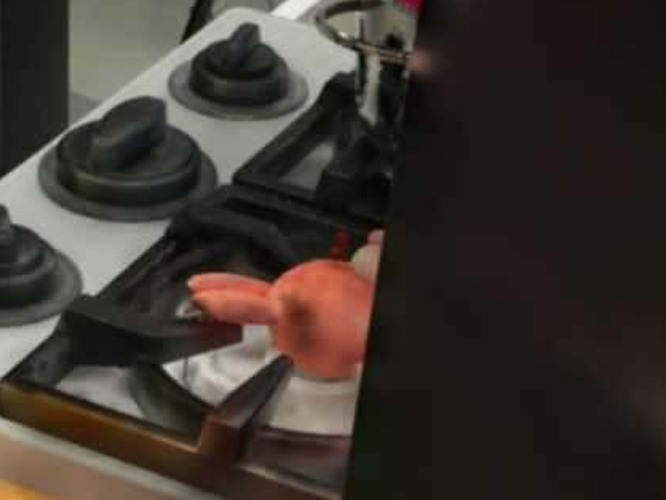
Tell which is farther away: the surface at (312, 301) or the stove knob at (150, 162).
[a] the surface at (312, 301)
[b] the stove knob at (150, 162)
[b]
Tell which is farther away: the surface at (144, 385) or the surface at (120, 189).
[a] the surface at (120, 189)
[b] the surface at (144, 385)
[a]
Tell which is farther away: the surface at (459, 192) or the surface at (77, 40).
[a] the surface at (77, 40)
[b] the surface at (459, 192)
[a]
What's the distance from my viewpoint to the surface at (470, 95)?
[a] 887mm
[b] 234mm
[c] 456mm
[c]
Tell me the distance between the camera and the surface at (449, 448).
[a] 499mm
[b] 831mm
[a]
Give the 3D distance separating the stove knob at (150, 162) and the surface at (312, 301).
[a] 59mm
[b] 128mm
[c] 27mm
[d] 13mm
[b]
